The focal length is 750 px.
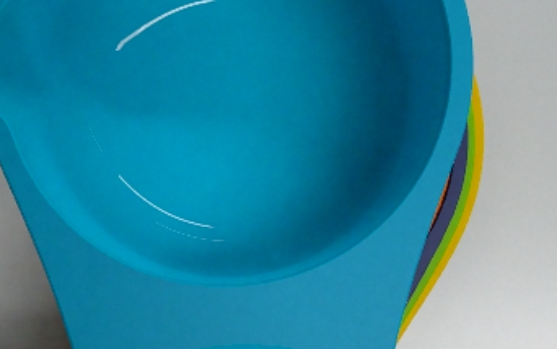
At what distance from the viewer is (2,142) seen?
0.096 metres

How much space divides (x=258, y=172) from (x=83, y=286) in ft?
0.142

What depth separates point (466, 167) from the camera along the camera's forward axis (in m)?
0.137

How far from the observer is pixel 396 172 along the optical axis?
0.379 ft

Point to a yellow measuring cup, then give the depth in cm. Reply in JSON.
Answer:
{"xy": [479, 121], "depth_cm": 13.9}

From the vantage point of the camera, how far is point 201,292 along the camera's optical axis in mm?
94

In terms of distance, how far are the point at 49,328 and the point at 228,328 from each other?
10.5 cm

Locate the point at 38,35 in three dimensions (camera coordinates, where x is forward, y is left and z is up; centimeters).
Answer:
(11.1, 3.6, 2.1)

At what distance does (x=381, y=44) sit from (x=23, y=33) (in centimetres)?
5.7

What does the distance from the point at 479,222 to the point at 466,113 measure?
0.323 feet

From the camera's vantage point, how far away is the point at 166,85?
0.426ft

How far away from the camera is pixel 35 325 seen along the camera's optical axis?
184 millimetres

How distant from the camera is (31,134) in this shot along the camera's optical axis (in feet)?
0.344

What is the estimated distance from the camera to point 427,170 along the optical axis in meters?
0.098

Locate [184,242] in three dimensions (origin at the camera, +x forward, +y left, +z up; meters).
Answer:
(0.123, 0.016, -0.011)
